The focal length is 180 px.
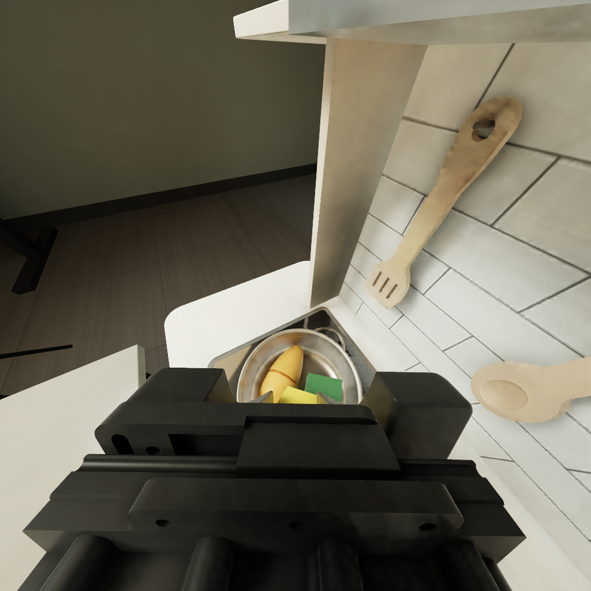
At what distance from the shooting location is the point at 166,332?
0.27 m

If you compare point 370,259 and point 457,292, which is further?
point 370,259

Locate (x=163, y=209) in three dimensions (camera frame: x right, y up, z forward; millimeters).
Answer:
(-1145, 741, 1546)

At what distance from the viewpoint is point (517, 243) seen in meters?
0.11

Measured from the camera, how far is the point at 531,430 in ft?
0.46

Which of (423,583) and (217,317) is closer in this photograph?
(423,583)

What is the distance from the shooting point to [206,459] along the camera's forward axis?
3.6 cm

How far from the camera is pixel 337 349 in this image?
201 mm

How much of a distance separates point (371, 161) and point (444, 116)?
48mm

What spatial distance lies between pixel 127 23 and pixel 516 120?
194.9 cm

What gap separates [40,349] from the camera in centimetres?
68.4

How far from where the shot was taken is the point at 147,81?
113.1 cm

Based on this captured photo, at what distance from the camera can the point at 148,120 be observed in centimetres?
124.2

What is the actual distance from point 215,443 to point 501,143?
0.17 meters

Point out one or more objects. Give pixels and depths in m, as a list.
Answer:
- wooden spoon [534, 393]: 0.111 m
- orange toy food [292, 369]: 0.201 m
- wooden slotted spatula [455, 165]: 0.103 m

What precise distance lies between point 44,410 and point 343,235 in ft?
1.86

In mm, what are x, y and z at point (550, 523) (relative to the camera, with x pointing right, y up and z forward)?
(219, -195, 153)
